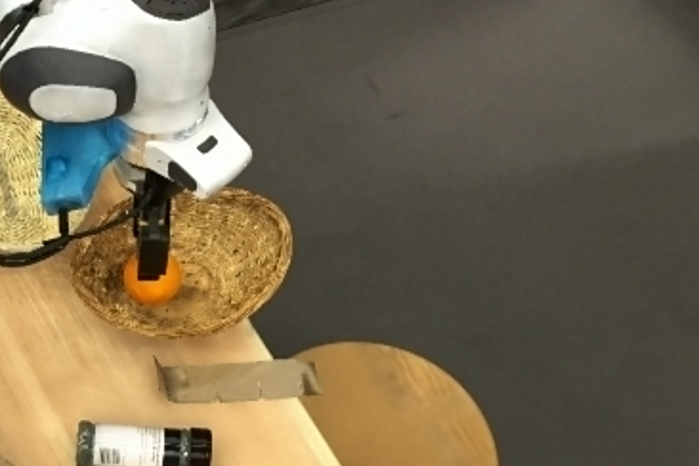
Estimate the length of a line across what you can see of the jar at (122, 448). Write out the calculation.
Physical size ≈ 10.4 cm
Edges: (76, 446), (190, 452)
Size in the image = √((190 − 76)² + (452 − 446)²) = 114 px
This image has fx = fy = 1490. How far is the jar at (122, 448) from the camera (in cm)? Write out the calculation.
Depth = focal length × physical size ÷ size in the image = 1490 × 10.4 ÷ 114 = 135.9 cm
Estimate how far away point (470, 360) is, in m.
2.792
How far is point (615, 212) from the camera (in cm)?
306.1
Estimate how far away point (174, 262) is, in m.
1.489
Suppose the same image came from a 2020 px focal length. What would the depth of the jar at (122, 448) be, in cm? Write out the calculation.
Depth = focal length × physical size ÷ size in the image = 2020 × 10.4 ÷ 114 = 184.3 cm
